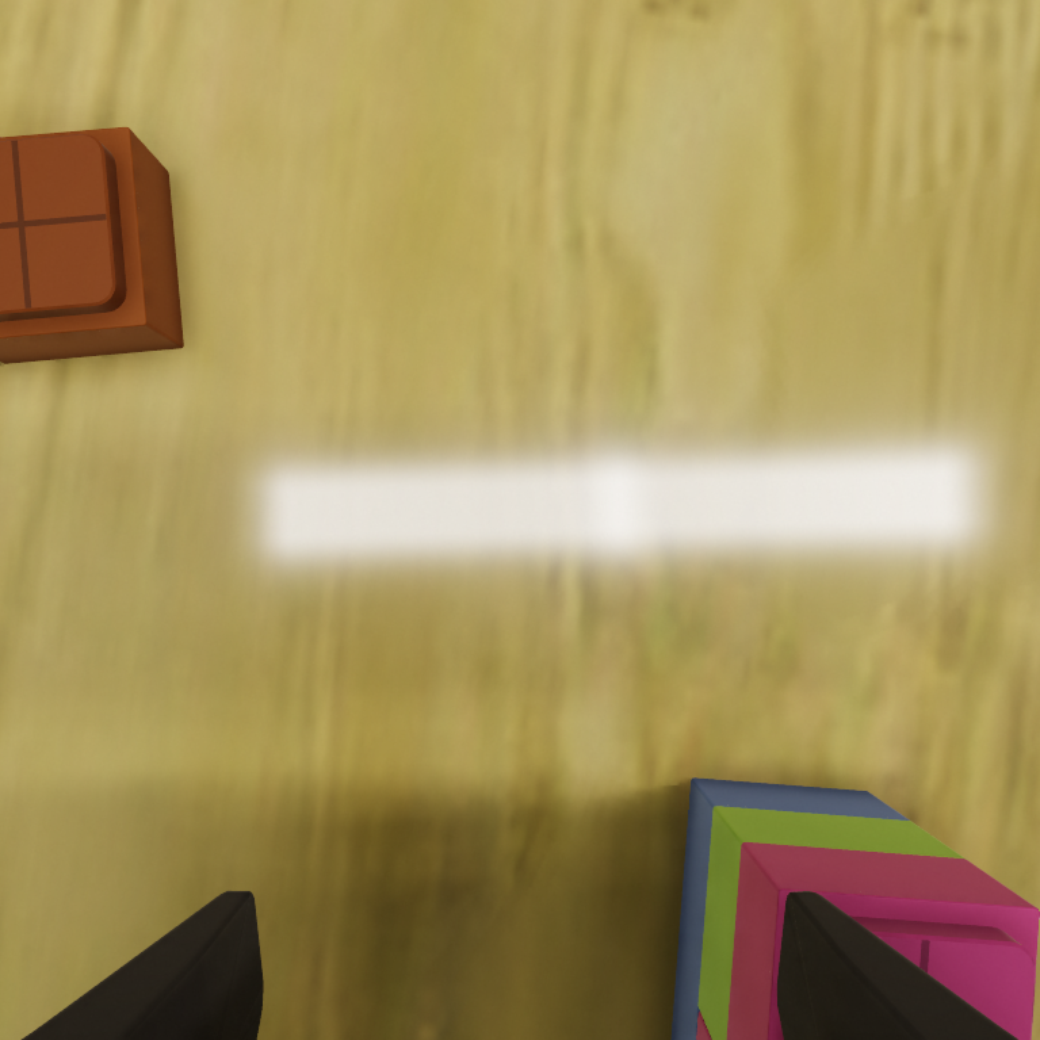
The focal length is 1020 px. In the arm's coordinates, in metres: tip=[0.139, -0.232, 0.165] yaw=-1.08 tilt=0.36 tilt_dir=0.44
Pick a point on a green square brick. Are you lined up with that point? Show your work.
Green square brick: at (721, 905)
Where the gripper would land: (512, 775)
Offset right in the picture ~ 0.031 m
Offset up in the picture ~ -0.013 m
Picture right, in the arm's axes = (cos(yaw), sin(yaw)) = (cos(-1.08), sin(-1.08)) = (0.471, -0.882)
Picture up, in the arm's axes = (-sin(yaw), cos(yaw)) = (0.882, 0.471)
Move = offset right * picture right + offset up * picture up = 0.031 * (0.471, -0.882) + (-0.013) * (0.882, 0.471) = (0.003, -0.033) m
New position = tip + move = (0.139, -0.232) + (0.003, -0.033) = (0.142, -0.265) m
Length of the move = sqrt(0.003**2 + (-0.033)**2) = 0.033 m
Lined up (within 0.02 m)? 0.033 >= 0.02, so no
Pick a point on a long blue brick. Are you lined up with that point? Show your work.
Long blue brick: at (822, 799)
Where the gripper would land: (512, 775)
Offset right in the picture ~ 0.052 m
Offset up in the picture ~ -0.002 m
Picture right, in the arm's axes = (cos(yaw), sin(yaw)) = (cos(-1.08), sin(-1.08)) = (0.471, -0.882)
Picture up, in the arm's axes = (-sin(yaw), cos(yaw)) = (0.882, 0.471)
Move = offset right * picture right + offset up * picture up = 0.052 * (0.471, -0.882) + (-0.002) * (0.882, 0.471) = (0.023, -0.047) m
New position = tip + move = (0.139, -0.232) + (0.023, -0.047) = (0.162, -0.279) m
Length of the move = sqrt(0.023**2 + (-0.047)**2) = 0.052 m
Lined up (within 0.02 m)? 0.052 >= 0.02, so no
